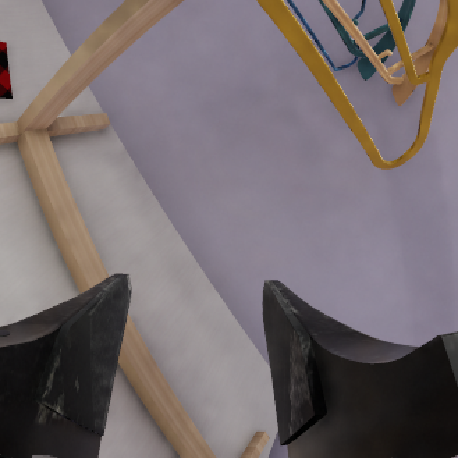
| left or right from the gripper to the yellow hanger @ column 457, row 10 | Right |
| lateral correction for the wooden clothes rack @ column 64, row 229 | Left by 17.1 cm |
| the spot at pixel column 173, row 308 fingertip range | 41.0 cm |
